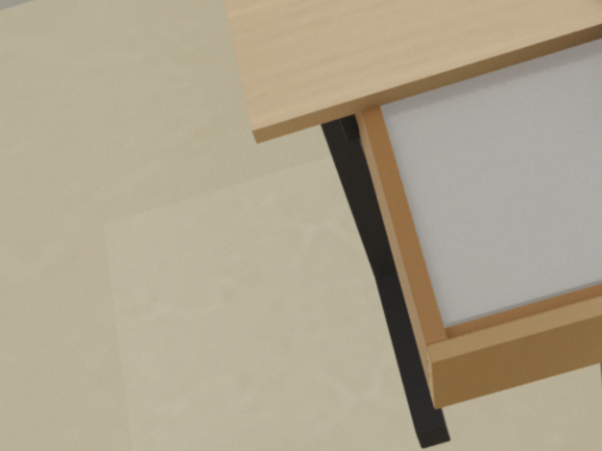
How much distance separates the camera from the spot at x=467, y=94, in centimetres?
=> Approximately 141 cm.
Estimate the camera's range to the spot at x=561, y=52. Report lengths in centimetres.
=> Approximately 141 cm.
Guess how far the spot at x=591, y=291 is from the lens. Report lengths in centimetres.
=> Approximately 125 cm.
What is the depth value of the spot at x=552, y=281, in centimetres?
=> Approximately 127 cm.
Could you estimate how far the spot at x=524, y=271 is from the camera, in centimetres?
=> Approximately 128 cm.
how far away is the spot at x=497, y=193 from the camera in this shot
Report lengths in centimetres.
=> Approximately 133 cm.
